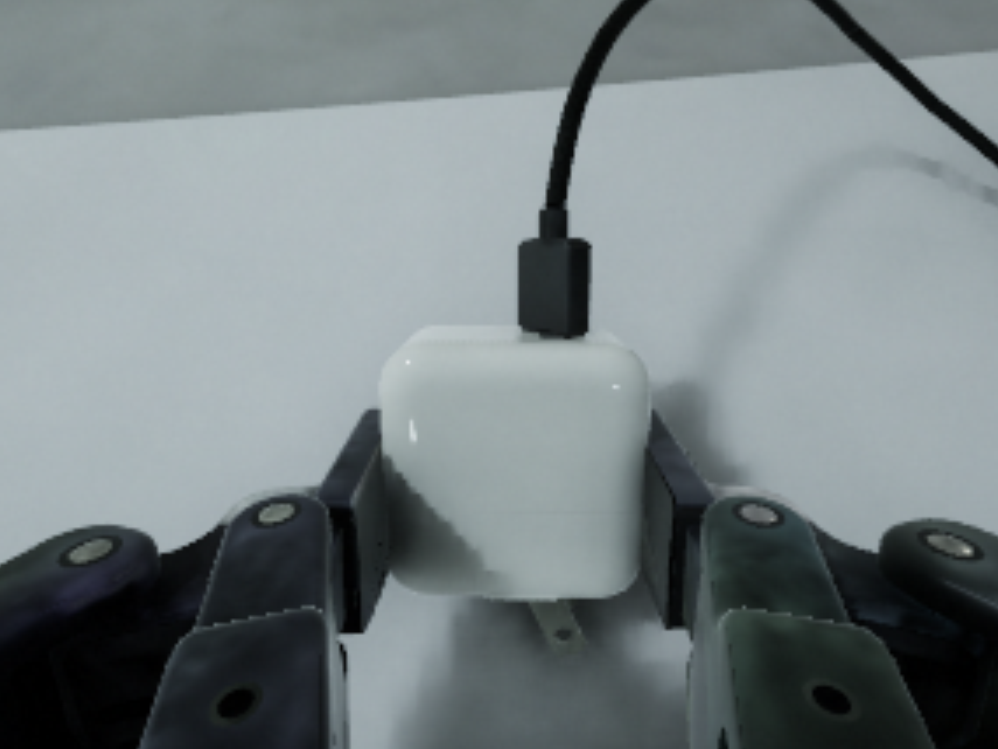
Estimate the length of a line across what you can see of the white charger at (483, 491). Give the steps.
Physical size ≈ 4.2 cm
Edge pixels: (386, 491), (644, 491)
Apparent size = 644 - 386 = 258 px
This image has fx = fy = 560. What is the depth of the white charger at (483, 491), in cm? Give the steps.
Depth = focal length × physical size / apparent size = 560 × 4.2 / 258 = 9.1 cm
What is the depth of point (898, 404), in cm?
14.0
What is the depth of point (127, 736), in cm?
6.1
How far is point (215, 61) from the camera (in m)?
0.251
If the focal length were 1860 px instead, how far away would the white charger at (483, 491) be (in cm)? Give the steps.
Depth = focal length × physical size / apparent size = 1860 × 4.2 / 258 = 30.3 cm
